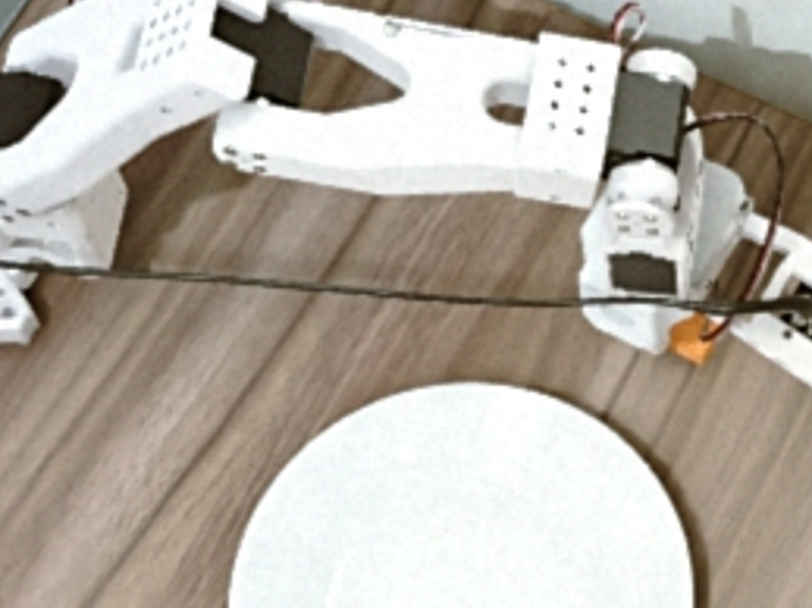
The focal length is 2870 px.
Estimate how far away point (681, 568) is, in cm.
108.5
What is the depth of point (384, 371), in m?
1.14
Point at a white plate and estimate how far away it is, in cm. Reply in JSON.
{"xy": [547, 606], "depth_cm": 109.2}
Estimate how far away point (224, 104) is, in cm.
96.0
